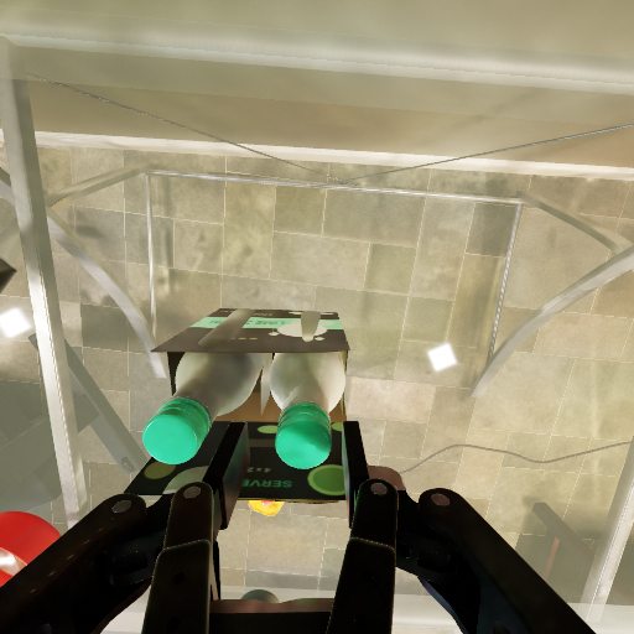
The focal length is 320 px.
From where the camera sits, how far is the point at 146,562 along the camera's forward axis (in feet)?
0.309

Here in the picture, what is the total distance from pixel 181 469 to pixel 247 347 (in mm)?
71

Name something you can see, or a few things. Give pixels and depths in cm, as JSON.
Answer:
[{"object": "bottle", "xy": [306, 374], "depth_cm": 17.9}]

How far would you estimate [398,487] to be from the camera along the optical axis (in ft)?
0.379

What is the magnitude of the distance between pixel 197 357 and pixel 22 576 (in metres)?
0.119

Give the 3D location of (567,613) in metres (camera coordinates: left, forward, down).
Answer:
(-0.051, 0.066, 0.061)

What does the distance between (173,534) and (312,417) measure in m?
0.069

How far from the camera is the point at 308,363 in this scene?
186 mm

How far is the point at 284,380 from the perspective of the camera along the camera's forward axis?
0.599ft

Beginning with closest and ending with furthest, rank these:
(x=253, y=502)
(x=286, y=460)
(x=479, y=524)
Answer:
(x=479, y=524) < (x=286, y=460) < (x=253, y=502)

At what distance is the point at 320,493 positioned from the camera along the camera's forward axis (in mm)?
153

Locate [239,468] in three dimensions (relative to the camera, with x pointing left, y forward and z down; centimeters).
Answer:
(3.1, 12.8, 6.0)

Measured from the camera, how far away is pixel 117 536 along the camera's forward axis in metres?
0.086

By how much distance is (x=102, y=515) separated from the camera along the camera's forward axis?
9.0cm

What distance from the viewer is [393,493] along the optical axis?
9.7cm

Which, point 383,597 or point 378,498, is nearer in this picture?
point 383,597

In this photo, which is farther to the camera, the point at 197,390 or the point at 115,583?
the point at 197,390

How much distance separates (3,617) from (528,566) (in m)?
0.113
